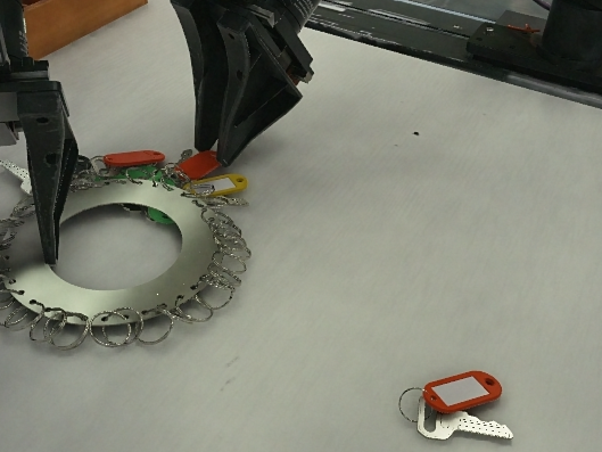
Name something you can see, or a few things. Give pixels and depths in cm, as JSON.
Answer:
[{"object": "red key tag", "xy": [195, 167], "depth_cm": 54.4}, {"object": "grey keyring", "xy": [186, 265], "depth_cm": 45.3}]

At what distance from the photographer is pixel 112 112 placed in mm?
615

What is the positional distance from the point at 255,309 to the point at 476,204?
0.20m

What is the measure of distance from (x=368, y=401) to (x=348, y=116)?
31.3 cm

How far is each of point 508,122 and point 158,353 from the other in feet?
1.30

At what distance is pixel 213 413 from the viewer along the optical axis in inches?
14.80

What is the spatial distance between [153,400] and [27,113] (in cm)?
16.2

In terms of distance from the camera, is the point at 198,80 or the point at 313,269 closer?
the point at 313,269

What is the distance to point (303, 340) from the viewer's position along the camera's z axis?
1.380 feet

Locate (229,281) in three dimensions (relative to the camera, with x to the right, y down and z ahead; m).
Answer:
(-0.043, 0.034, 0.438)

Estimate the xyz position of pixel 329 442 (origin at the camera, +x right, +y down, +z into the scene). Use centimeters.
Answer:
(1.4, 11.0, 36.7)

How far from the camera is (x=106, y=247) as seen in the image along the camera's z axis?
18.70 inches

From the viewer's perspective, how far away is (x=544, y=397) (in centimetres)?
39.8

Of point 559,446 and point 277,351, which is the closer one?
point 559,446

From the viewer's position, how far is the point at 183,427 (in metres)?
0.37

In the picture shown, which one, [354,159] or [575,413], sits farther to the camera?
[354,159]

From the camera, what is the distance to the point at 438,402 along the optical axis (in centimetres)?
37.8

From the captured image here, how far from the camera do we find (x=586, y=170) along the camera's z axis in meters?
0.59
